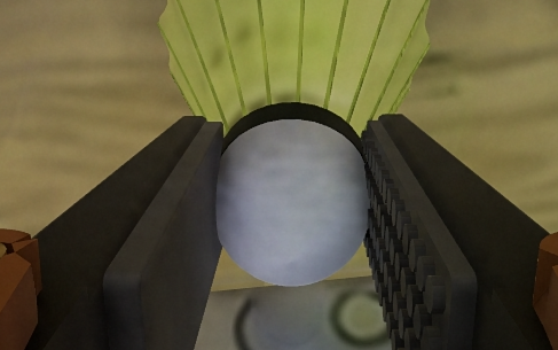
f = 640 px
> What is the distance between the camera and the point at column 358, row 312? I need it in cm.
23.7
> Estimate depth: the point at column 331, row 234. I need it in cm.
9.3
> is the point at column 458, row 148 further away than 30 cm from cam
no
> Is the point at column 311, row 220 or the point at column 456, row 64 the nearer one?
point at column 311, row 220
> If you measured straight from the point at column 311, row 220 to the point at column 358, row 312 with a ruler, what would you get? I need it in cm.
15.5
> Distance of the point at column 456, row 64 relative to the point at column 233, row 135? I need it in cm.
11.1
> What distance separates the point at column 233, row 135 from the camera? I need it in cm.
10.5
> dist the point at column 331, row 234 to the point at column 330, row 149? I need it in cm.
1.3
